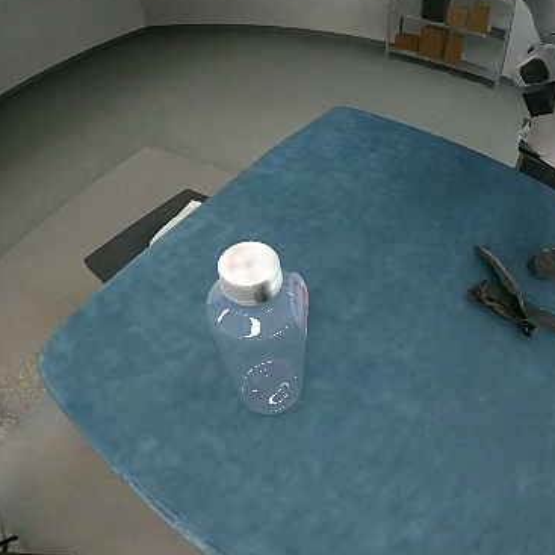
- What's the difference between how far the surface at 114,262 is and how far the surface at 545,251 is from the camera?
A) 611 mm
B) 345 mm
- A
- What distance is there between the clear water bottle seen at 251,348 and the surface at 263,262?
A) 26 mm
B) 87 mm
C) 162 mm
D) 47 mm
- D
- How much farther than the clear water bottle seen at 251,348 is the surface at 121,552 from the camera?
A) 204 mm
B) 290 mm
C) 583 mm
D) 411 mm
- C
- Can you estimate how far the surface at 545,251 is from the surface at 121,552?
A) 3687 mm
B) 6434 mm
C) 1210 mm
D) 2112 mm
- C
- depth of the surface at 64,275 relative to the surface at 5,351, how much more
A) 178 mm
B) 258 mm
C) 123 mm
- B
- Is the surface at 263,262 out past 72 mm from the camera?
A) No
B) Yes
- B
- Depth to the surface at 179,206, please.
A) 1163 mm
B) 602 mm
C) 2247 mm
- A
